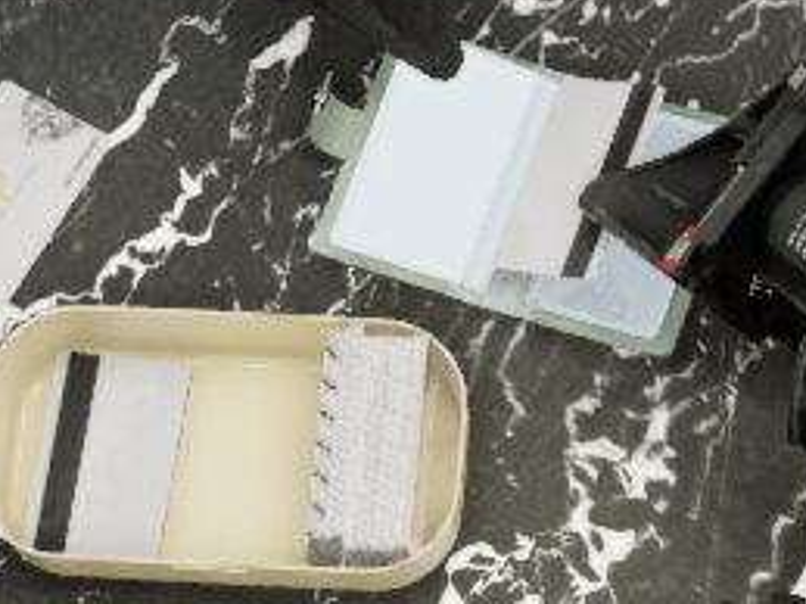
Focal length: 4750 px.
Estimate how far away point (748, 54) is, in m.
1.951
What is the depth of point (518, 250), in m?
1.898
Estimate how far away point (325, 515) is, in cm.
183.0
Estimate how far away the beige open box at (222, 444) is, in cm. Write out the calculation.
Actual size ≈ 10.5 cm
Edge pixels: (215, 581), (229, 311)
Size in the image = √((229 - 215)² + (581 - 311)²) = 270 px
Depth = focal length × actual size / size in the image = 4750 × 10.5 / 270 = 184.7 cm
